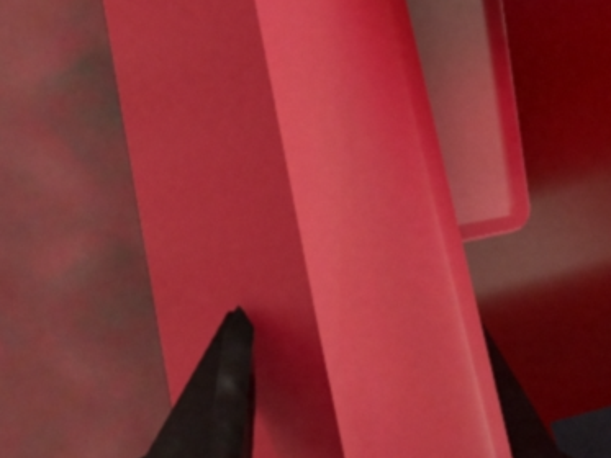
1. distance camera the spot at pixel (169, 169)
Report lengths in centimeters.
20.1
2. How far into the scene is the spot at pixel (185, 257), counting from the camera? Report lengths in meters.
0.202
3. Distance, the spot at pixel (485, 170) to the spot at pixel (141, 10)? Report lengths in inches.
1.8
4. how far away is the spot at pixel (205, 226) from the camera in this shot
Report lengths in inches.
7.5
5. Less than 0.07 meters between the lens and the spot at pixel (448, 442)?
nope
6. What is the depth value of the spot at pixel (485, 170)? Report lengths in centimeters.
17.1
